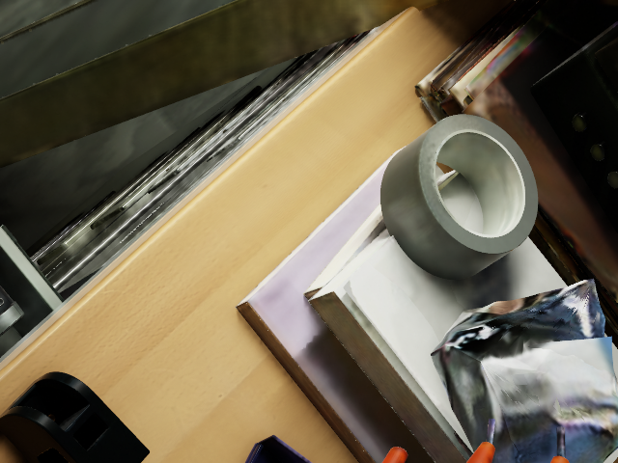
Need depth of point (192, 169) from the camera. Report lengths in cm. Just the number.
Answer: 177
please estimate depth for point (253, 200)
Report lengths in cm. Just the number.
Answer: 159
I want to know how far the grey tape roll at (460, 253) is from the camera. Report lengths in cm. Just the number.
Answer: 153
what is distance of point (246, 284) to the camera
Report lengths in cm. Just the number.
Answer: 156
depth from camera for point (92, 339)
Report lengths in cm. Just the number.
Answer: 147
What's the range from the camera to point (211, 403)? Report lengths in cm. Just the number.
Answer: 151
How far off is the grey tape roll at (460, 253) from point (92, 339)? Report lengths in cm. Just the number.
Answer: 26
